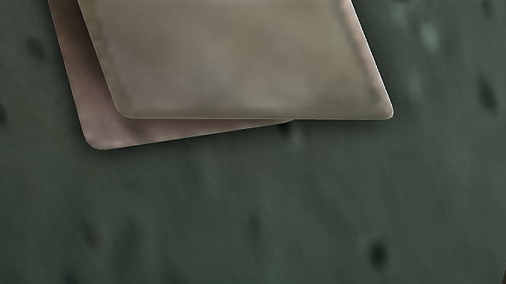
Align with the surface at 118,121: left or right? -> left
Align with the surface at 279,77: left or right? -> right
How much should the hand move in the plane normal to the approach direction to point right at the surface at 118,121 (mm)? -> 39 to the left, 34 down
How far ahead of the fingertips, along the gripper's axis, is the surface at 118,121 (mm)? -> 142
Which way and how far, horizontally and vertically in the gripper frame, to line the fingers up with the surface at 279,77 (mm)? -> 15 to the right, 17 down
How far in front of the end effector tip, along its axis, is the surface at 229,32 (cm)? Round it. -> 14
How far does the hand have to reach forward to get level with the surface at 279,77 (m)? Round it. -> 0.14
